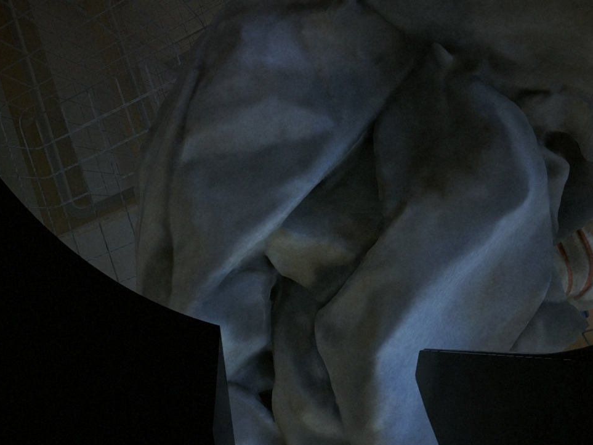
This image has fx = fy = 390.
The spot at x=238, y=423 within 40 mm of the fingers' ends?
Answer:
no
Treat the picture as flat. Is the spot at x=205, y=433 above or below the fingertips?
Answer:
below
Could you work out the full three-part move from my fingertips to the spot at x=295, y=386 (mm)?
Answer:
left 3 mm / down 57 mm / forward 41 mm
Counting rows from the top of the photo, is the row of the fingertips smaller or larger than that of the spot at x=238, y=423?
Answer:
smaller
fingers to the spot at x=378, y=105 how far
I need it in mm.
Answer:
142 mm
